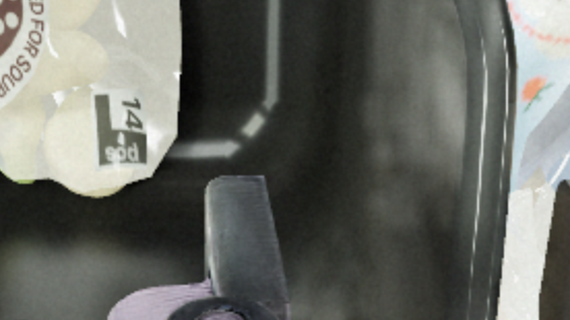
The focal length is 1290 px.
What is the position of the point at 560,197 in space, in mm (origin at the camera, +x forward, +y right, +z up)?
(169, 35, -5)

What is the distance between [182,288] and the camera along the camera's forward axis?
141mm

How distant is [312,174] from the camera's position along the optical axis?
306mm

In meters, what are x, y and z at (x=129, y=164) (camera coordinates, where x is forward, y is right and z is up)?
(0.300, -0.036, -0.001)

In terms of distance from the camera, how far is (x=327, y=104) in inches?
11.93

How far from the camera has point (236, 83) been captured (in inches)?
12.39

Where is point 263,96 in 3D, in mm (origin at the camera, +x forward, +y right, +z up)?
(315, -5, 15)

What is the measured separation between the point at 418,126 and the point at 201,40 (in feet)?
0.443

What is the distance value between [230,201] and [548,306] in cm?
4.6

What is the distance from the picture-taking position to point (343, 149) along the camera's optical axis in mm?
284

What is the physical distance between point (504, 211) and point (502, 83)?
0.61 inches

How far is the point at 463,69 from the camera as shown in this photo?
0.148 meters

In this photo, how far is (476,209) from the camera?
149mm

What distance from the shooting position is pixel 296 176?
1.018ft

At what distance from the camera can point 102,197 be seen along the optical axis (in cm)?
31.4
